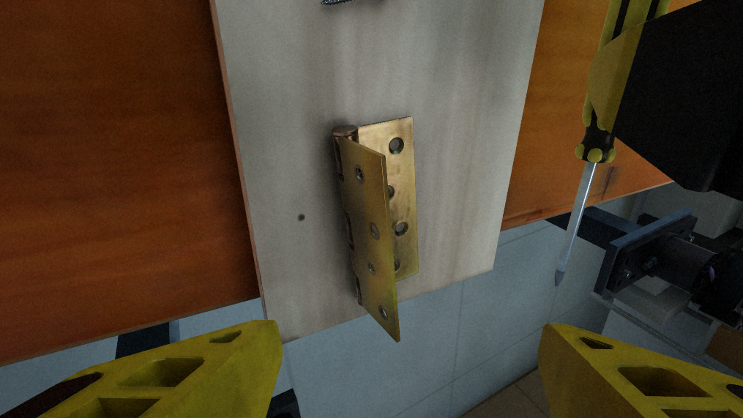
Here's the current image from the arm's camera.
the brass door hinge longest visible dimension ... 0.111 metres
